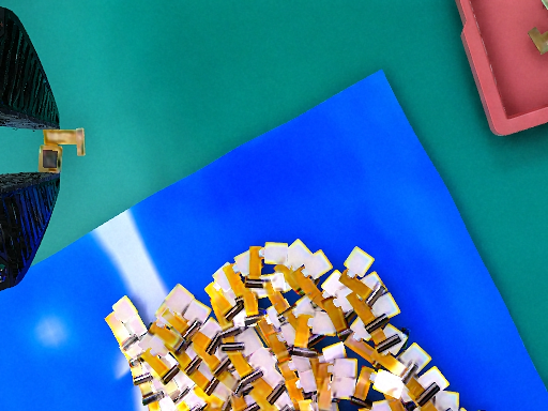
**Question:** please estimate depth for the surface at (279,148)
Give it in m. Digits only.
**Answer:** 0.206

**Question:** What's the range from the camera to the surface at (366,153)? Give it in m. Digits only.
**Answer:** 0.199

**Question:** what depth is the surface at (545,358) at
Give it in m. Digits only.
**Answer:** 0.194

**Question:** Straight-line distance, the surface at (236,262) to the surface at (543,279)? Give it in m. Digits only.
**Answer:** 0.106

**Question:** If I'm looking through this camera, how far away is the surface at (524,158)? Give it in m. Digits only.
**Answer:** 0.190

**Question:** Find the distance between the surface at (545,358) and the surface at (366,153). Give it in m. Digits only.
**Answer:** 0.092

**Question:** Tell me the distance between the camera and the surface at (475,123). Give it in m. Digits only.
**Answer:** 0.192

